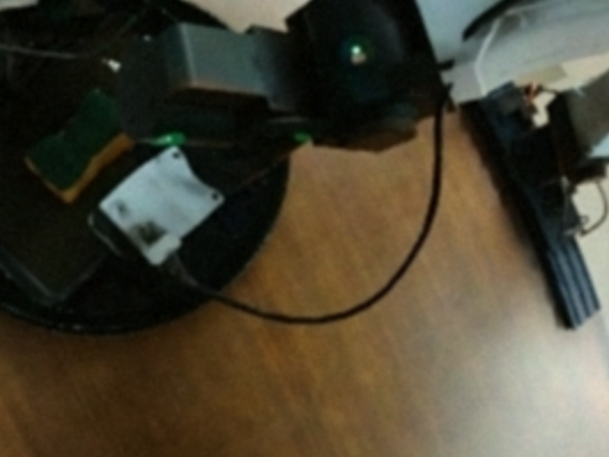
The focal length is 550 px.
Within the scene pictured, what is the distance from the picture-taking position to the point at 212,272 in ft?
1.64

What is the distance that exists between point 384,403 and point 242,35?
0.39 metres

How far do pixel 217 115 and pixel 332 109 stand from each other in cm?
5.9

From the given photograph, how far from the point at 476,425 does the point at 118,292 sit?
407mm

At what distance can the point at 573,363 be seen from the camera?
626 millimetres

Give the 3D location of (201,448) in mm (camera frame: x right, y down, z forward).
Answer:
(-91, 203, 472)

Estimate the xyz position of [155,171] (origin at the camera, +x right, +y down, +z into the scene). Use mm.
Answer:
(-97, -39, 353)

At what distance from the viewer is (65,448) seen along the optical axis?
43.3cm

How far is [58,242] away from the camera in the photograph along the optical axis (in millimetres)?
440

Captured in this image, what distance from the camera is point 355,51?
262mm

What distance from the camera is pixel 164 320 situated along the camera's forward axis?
0.46 m

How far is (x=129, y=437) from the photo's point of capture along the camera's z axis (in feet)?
1.49

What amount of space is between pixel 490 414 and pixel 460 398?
0.156 ft

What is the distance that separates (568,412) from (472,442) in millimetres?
155

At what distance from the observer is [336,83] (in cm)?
27.0

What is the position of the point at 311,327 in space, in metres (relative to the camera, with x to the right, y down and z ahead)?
(0.007, 0.094, 0.526)

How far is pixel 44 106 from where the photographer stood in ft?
1.50
